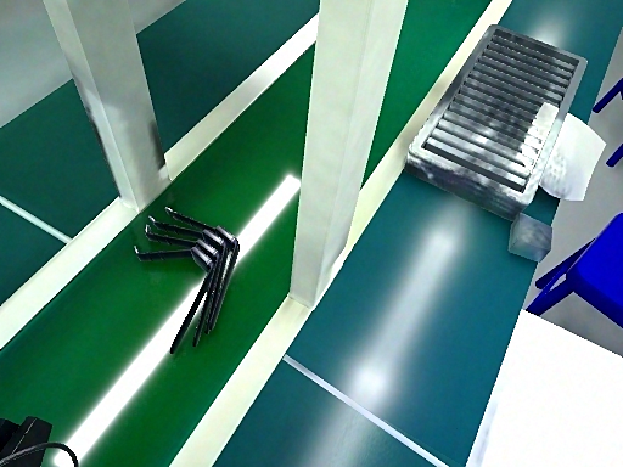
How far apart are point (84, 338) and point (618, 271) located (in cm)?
107.9

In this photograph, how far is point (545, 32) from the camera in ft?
3.73

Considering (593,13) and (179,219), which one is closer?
(179,219)

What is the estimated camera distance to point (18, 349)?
628 millimetres

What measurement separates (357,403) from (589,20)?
1.08 m

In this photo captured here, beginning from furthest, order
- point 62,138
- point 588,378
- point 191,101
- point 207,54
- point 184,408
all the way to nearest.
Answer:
point 207,54, point 191,101, point 62,138, point 588,378, point 184,408

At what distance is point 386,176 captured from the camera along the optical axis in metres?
0.84

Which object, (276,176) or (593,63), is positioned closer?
(276,176)

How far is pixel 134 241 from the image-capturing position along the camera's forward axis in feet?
2.40

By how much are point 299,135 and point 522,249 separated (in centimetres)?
40.9

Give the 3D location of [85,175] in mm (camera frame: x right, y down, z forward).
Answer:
(-352, -90, 792)

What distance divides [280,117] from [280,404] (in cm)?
50.8

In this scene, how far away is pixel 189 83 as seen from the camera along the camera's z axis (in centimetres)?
93.7

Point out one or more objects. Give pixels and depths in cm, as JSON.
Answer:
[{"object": "small grey block", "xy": [527, 231], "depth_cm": 75.7}, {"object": "black watch", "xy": [212, 237], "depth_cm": 70.2}, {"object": "grey tray", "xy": [498, 102], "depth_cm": 90.1}]

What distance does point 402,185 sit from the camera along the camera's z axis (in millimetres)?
835

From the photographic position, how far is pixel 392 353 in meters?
0.66

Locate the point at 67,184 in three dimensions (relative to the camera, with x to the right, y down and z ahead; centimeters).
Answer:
(-37.5, -7.6, 77.9)

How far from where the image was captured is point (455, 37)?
1099 millimetres
